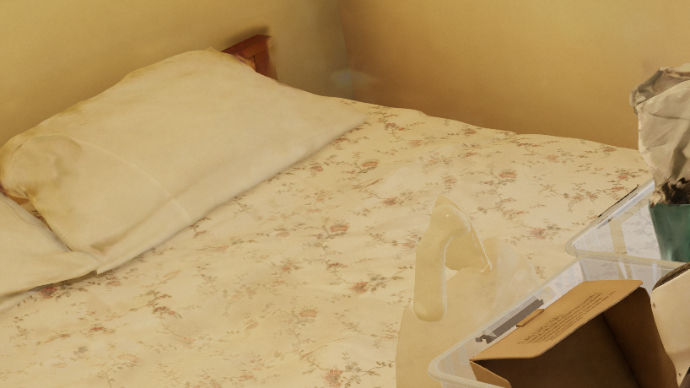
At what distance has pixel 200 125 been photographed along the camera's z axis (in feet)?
10.69

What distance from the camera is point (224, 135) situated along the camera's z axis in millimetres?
3258

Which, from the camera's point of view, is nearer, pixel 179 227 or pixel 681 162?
pixel 681 162

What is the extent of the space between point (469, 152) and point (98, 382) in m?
0.99

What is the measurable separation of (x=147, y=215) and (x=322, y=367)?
680 mm

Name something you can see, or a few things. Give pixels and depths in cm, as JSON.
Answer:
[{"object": "pillow", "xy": [112, 144], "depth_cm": 309.3}]

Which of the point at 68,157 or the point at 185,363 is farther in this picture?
the point at 68,157

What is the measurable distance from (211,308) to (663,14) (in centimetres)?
117.9

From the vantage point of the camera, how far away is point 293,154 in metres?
3.35

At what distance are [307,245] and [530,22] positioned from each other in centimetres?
94.8

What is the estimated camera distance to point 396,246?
2901 mm

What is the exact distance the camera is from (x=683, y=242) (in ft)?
7.47

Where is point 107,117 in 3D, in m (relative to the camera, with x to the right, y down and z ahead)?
(-0.480, -0.154, 3.176)

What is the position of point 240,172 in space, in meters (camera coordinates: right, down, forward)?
(-0.216, -0.045, 3.251)

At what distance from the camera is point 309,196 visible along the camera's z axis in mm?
3217

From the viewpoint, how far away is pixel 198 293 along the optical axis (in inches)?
112.41

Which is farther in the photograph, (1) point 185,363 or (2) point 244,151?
(2) point 244,151

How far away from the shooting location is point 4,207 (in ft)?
10.02
